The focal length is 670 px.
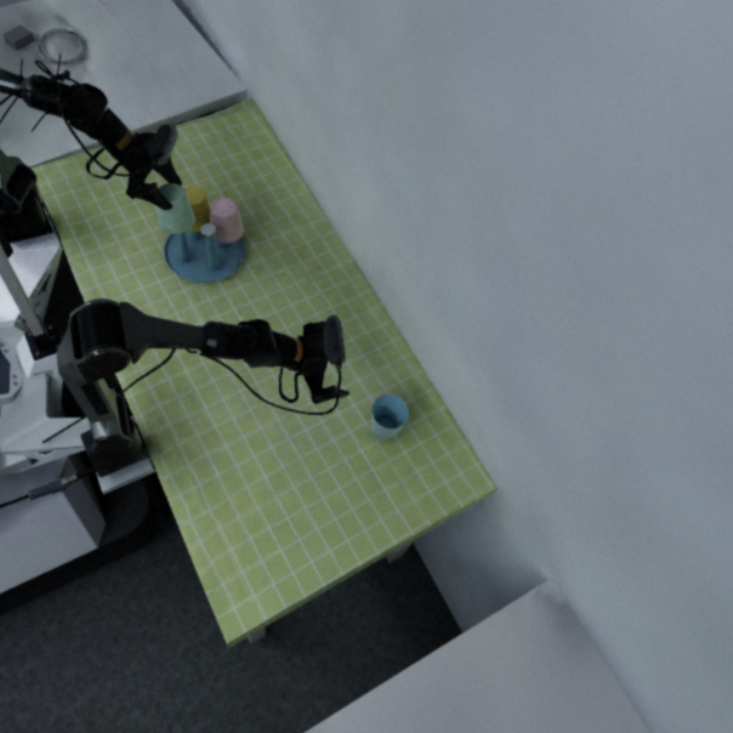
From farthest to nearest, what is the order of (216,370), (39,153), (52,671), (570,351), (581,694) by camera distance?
1. (52,671)
2. (39,153)
3. (216,370)
4. (581,694)
5. (570,351)

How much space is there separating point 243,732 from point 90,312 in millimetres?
1330

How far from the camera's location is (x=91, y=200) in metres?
1.595

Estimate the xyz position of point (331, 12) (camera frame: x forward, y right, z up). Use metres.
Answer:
(1.236, -0.065, 0.667)

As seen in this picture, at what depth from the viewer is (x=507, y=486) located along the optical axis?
1.346 metres

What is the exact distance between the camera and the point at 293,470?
4.441 feet

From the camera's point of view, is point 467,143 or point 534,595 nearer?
point 467,143

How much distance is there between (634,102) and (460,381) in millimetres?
723

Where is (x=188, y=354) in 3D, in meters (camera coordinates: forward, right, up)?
(1.441, -0.380, 0.026)

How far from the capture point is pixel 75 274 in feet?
4.909

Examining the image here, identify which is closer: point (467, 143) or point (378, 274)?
point (467, 143)

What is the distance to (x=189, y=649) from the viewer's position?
1864 millimetres

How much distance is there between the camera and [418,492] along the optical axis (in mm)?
1366

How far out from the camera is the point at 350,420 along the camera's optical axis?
4.654 feet

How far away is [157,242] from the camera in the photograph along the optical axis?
5.131 ft

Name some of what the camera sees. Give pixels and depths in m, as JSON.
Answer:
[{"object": "light blue cup", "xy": [391, 420], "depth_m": 1.426}, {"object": "pink cup", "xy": [223, 220], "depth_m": 1.459}, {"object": "green cup", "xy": [179, 211], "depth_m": 1.348}]

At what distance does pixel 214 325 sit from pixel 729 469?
28.89 inches

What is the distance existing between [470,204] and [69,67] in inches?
52.10
